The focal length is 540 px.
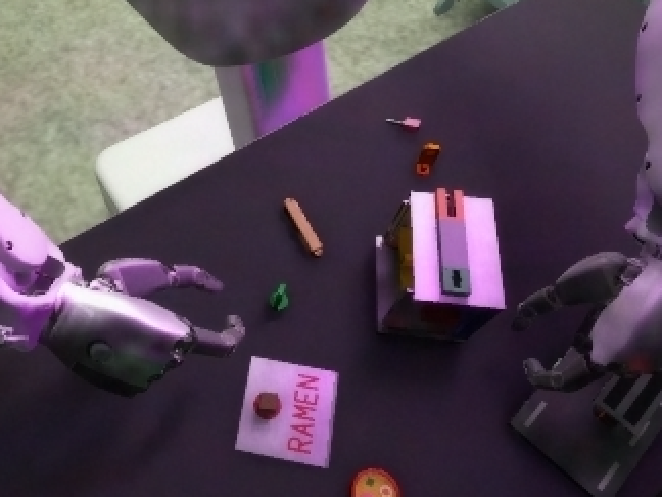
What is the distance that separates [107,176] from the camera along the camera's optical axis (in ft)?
4.172

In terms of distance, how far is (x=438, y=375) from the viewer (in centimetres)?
62.7

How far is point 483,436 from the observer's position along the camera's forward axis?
602 mm

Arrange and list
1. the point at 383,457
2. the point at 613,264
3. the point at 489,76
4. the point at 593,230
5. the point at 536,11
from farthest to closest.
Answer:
the point at 536,11
the point at 489,76
the point at 593,230
the point at 383,457
the point at 613,264

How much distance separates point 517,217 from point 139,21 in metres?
1.672

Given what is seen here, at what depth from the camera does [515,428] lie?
60.4 cm

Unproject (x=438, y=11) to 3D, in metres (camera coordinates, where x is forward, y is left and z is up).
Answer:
(2.115, -0.338, 0.844)

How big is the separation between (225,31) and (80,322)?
0.319 meters

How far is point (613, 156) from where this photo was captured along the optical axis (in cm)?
83.6

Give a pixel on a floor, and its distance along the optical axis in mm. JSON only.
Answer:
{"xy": [393, 273], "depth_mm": 666}

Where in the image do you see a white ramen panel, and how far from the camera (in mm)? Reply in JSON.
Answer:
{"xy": [301, 434], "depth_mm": 558}

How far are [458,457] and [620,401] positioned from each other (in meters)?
0.160

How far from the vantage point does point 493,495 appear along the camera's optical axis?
1.881 ft

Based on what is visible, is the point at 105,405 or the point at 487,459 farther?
the point at 487,459

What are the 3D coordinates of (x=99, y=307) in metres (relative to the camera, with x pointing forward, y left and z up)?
(0.386, 0.184, -0.046)

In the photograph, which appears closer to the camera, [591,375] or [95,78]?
[591,375]

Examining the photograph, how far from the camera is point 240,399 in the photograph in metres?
0.566

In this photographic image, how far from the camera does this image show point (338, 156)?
0.755 m

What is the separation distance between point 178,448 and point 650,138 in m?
0.501
